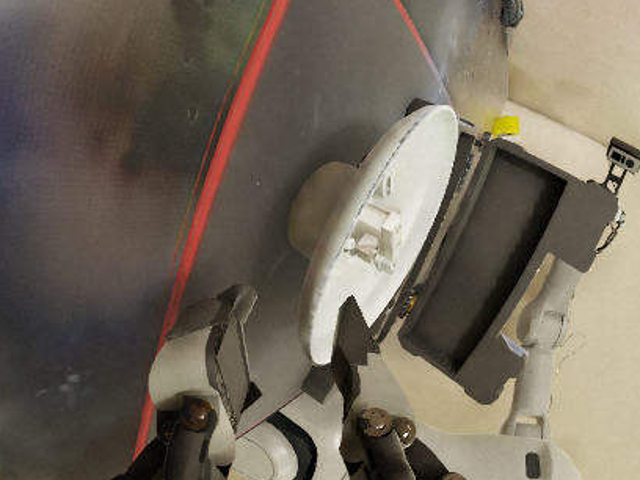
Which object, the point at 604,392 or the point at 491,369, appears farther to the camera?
the point at 604,392

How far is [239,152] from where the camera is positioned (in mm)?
123

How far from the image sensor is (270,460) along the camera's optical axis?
458 mm

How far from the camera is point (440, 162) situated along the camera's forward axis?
0.20 m

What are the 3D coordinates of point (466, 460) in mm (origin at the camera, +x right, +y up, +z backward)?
(229, -330, -431)

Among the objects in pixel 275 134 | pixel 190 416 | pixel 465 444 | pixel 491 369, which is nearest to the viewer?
pixel 190 416

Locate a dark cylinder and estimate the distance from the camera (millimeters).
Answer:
(515, 14), 356 millimeters

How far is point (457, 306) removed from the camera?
1.480 feet

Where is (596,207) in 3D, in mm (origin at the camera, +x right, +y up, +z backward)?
(298, 33, -297)

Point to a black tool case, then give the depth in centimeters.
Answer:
(488, 258), 41.3 centimeters

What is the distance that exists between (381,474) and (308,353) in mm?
68

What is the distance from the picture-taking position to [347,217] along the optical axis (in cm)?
10.9

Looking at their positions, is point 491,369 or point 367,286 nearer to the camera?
point 367,286

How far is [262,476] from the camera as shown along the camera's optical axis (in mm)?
470

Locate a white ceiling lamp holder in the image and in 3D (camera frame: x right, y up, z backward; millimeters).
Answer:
(424, 159), at (58, 44, -185)

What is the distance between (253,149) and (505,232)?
14.47 inches

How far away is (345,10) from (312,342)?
0.503 feet

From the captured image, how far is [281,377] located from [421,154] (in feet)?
0.71

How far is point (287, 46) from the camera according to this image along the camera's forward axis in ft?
0.38

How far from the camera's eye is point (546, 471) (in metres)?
0.36
